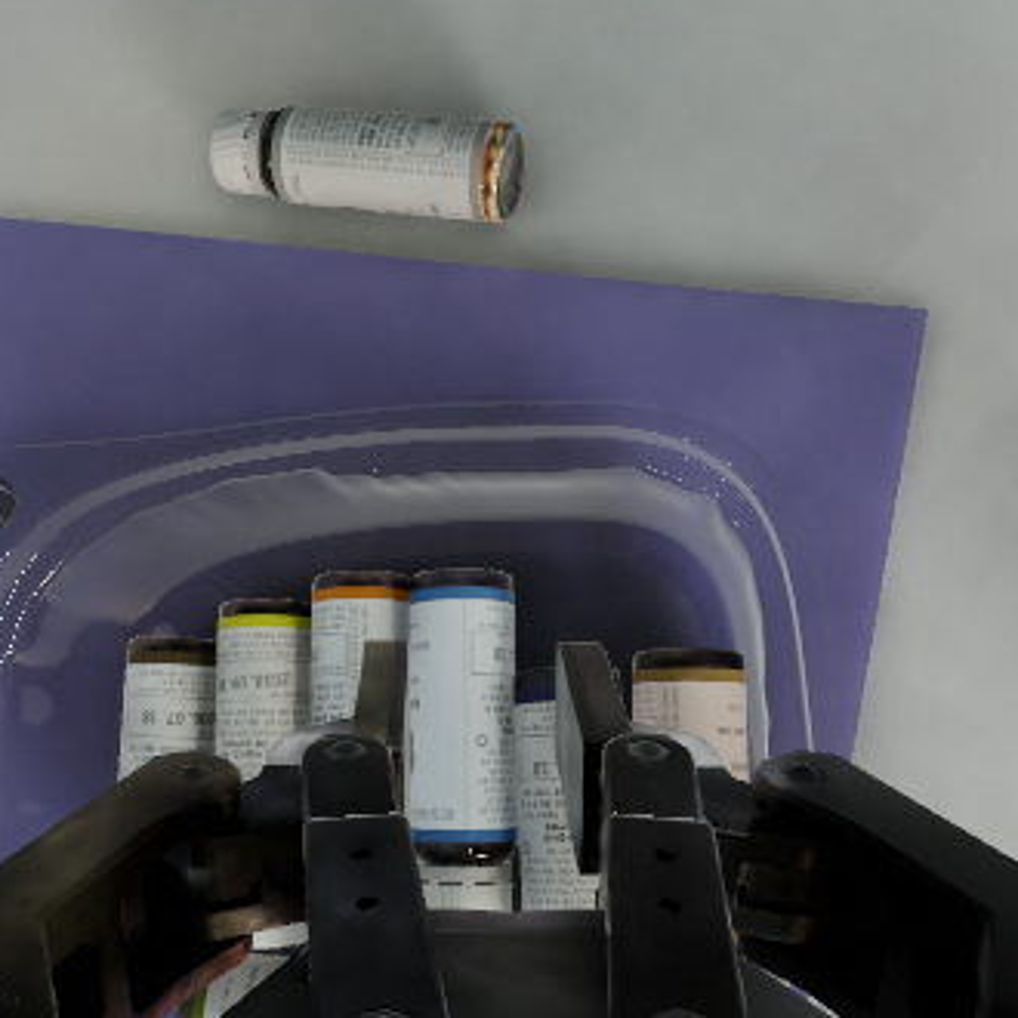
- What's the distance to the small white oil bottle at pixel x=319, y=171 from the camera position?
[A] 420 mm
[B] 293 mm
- B
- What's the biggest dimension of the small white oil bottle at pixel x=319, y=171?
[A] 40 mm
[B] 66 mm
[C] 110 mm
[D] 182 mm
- B
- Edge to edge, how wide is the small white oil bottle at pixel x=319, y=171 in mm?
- 24 mm.
